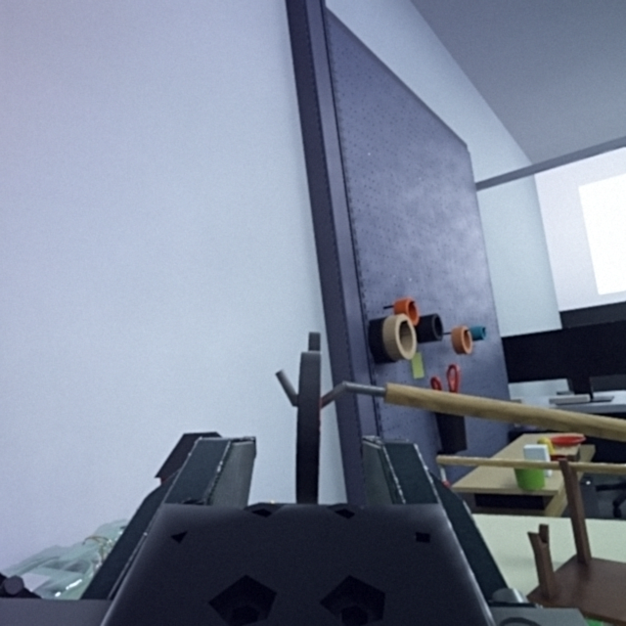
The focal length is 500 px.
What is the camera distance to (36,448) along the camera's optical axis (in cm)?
68.2

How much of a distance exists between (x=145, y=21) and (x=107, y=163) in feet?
1.124

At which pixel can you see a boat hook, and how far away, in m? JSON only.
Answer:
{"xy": [490, 413], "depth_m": 0.194}

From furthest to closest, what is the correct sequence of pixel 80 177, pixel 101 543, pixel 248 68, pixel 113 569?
1. pixel 248 68
2. pixel 80 177
3. pixel 101 543
4. pixel 113 569

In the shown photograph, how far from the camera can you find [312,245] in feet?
4.426

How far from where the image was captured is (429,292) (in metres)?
1.823

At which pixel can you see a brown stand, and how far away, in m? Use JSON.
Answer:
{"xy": [585, 591], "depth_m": 0.432}

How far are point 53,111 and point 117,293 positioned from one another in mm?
298

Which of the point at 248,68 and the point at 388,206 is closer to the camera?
the point at 248,68

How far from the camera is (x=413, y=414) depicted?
153.7 cm

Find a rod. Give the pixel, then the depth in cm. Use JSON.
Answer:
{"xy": [514, 464], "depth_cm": 53.9}

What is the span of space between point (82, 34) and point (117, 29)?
0.087 m

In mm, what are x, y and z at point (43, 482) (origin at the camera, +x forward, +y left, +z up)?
(682, 365, -230)

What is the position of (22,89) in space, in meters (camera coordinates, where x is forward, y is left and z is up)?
(0.750, 0.433, 0.333)

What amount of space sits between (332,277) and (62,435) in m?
0.782

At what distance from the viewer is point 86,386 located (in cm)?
75.6

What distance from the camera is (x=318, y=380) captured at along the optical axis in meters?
0.133

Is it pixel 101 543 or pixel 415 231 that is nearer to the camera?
pixel 101 543

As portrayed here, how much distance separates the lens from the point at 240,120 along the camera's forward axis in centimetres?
117.9

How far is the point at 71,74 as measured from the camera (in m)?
0.825
